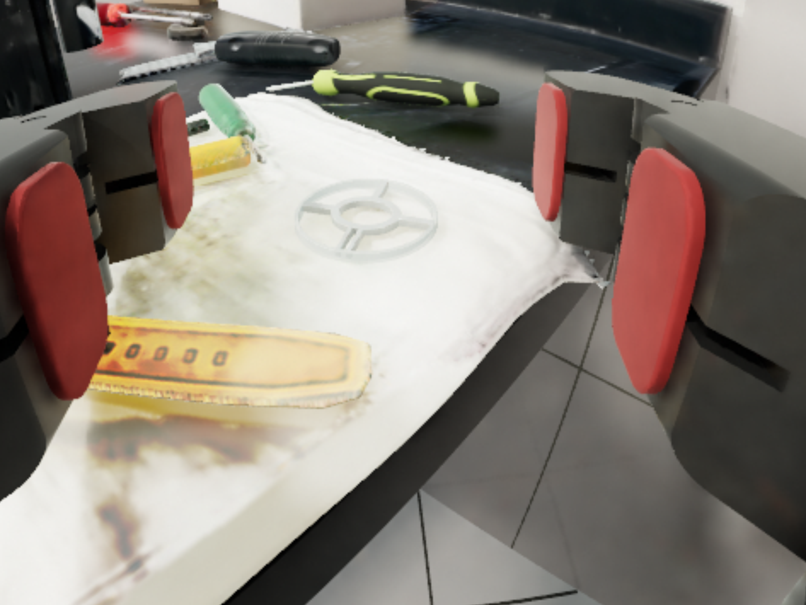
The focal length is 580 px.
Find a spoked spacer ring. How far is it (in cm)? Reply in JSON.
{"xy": [362, 229], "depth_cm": 16.6}
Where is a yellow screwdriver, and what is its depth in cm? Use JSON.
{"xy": [210, 154], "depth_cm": 19.9}
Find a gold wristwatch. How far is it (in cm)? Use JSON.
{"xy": [297, 363], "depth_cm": 12.5}
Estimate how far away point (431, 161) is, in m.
0.21
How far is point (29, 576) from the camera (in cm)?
8.9
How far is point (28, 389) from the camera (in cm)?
6.9
